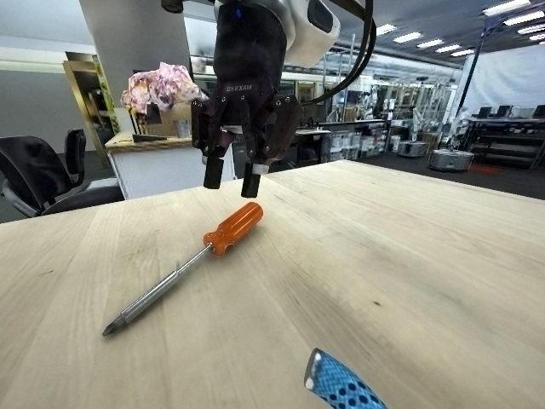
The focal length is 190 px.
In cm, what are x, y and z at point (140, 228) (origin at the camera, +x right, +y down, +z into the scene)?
(-19.2, 3.5, 28.1)

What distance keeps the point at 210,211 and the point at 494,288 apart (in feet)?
1.130

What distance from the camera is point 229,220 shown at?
0.234 metres

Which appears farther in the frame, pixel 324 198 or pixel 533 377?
pixel 324 198

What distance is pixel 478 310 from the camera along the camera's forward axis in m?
0.154

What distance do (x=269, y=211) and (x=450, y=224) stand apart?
0.851ft

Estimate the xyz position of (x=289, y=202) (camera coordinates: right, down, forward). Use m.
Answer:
(0.030, -0.004, 0.353)

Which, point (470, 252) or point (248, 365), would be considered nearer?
point (248, 365)

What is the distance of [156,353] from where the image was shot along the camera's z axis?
0.132 meters

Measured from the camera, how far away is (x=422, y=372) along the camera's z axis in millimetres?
118

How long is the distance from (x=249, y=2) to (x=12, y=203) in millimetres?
1729

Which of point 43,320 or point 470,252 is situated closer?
point 43,320

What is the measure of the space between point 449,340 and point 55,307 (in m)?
0.311

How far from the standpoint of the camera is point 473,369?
0.119m

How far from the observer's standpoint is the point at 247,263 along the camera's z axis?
209mm

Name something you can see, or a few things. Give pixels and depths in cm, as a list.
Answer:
- orange screwdriver [250,217]: 24.8 cm
- blue rope [347,389]: 6.1 cm

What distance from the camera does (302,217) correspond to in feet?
0.981

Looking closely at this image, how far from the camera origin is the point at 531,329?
0.140 m
